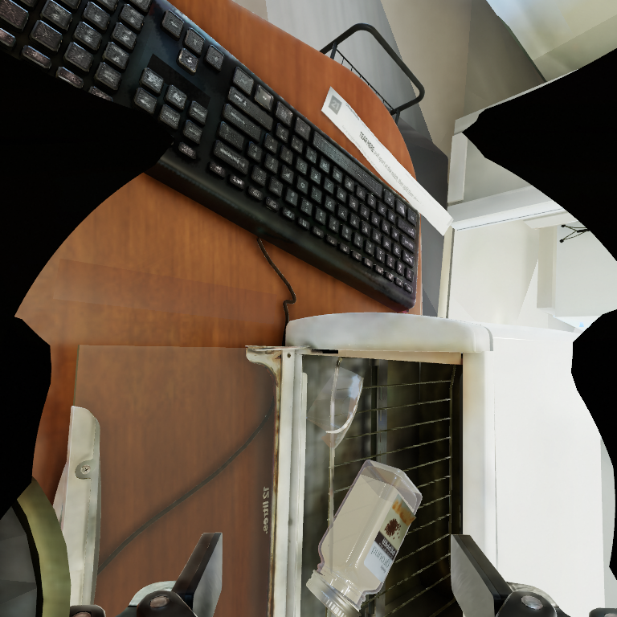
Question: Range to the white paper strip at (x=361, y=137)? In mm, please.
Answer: 482 mm.

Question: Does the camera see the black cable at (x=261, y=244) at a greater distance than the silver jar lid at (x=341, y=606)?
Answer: Yes.

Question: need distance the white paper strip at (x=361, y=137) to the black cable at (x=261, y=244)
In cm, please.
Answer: Estimated: 20.2 cm.

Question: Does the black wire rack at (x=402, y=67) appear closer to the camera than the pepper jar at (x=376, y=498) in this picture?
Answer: No.

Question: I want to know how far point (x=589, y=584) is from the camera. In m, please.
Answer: Maybe 0.340 m.

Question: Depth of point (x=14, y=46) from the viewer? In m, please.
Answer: It's about 0.249 m away.

